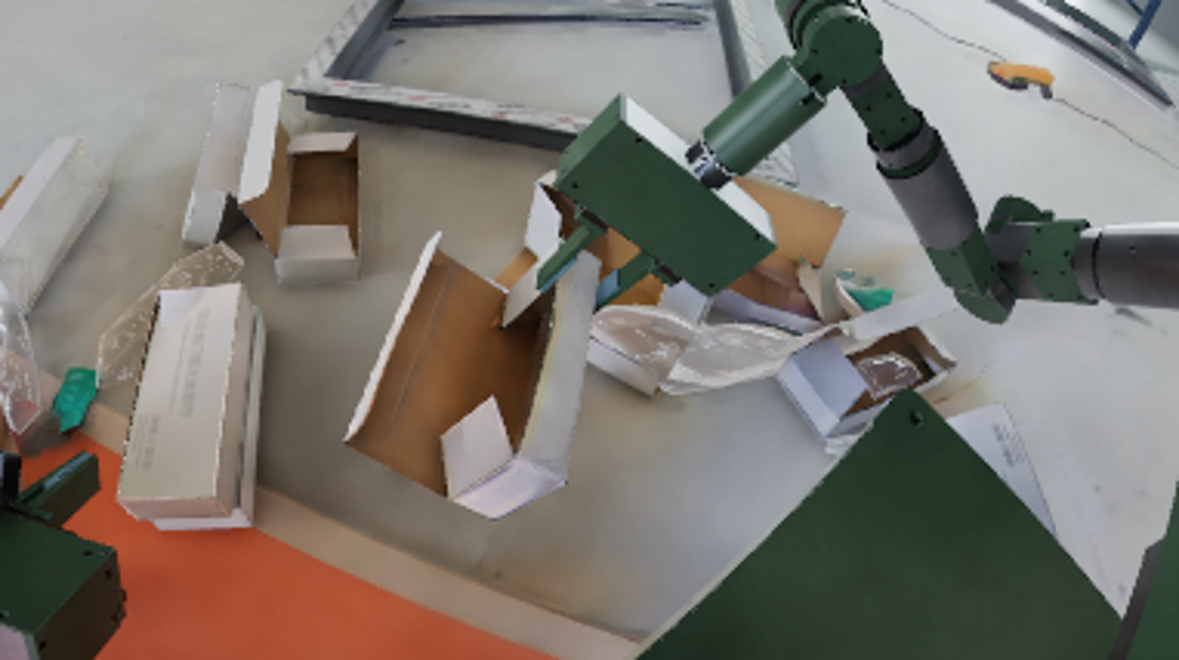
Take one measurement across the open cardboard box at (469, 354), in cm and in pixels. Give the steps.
Actual size ≈ 14.9 cm
Endpoints: (394, 323), (579, 401)
Size in pixels = √((579 − 394)² + (401 − 323)²) = 201 px
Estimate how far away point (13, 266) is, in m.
0.647
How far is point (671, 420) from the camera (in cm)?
68.0
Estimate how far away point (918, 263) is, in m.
0.874
